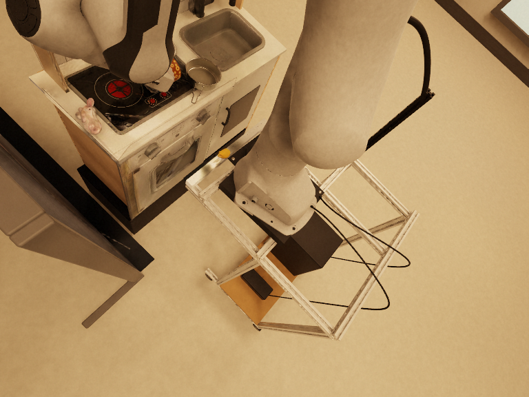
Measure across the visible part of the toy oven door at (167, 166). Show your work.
Physical span ≈ 32.6 cm
Edges: (133, 194), (211, 132)
Span in pixels = √((211 - 133)² + (194 - 132)²) = 100 px
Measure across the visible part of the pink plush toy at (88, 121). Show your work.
Physical span ≈ 6.9 cm
Edges: (84, 106), (93, 134)
Span in pixels = √((93 - 84)² + (134 - 106)²) = 29 px
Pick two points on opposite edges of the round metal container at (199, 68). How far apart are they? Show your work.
Physical span ≈ 9.3 cm
Edges: (188, 82), (221, 74)
Span in pixels = √((221 - 188)² + (82 - 74)²) = 34 px
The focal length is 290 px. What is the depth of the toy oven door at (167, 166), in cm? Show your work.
Depth = focal length · physical span / span in pixels = 290 · 32.6 / 100 = 94.5 cm
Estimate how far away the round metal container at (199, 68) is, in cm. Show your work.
Depth = focal length · physical span / span in pixels = 290 · 9.3 / 34 = 79.3 cm
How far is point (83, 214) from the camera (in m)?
1.207
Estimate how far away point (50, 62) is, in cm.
59.6
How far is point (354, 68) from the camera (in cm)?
30.9
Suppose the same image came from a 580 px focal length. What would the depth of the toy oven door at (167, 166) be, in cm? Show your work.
Depth = focal length · physical span / span in pixels = 580 · 32.6 / 100 = 189.1 cm
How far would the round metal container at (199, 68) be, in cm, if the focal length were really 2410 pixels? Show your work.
Depth = focal length · physical span / span in pixels = 2410 · 9.3 / 34 = 659.2 cm
